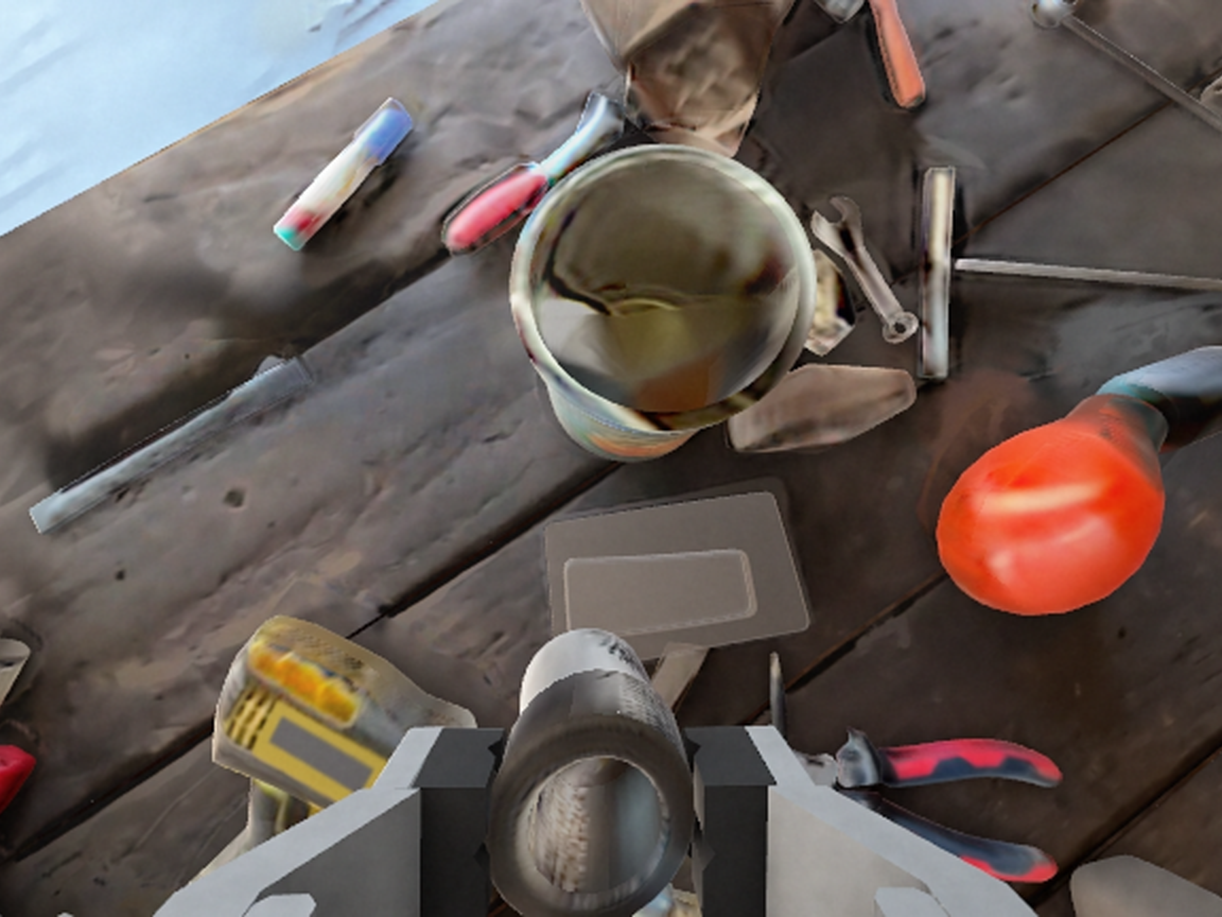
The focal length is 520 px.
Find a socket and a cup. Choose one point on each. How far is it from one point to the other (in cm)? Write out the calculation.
Socket: pixel (618, 786), depth ≈ 9.2 cm
Cup: pixel (631, 308), depth ≈ 31.7 cm
Difference across the image ≈ 15.1 cm
Depth difference = 31.7 − 9.2 = 22.5 cm
Distance = √(difference across the image² + depth difference²) = √(15.1² + 22.5²) = 27.1 cm
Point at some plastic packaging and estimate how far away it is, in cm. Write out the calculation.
Pixel: (592, 565)
Opposite edges: (549, 598), (792, 561)
Size in pixels = √((792 − 549)² + (598 − 561)²) = 246 px
Real size ≈ 14.2 cm
Depth = focal length × real size / size in pixels = 520 × 14.2 / 246 = 30.0 cm
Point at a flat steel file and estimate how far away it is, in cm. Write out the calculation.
Pixel: (170, 442)
Opposite edges: (34, 523), (302, 366)
Size in pixels = √((302 − 34)² + (523 − 366)²) = 311 px
Real size ≈ 17.2 cm
Depth = focal length × real size / size in pixels = 520 × 17.2 / 311 = 28.8 cm
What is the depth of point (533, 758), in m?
0.068
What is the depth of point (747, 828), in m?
0.066
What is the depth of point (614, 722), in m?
0.069
